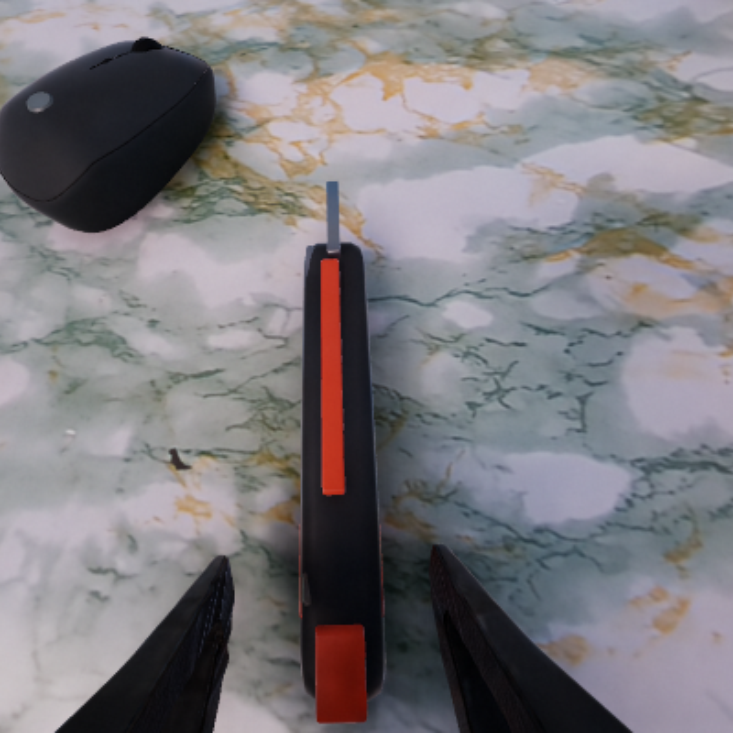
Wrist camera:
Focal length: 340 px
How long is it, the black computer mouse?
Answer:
Roughly 3.4 inches.
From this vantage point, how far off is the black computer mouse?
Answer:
About 4.7 inches from the camera.
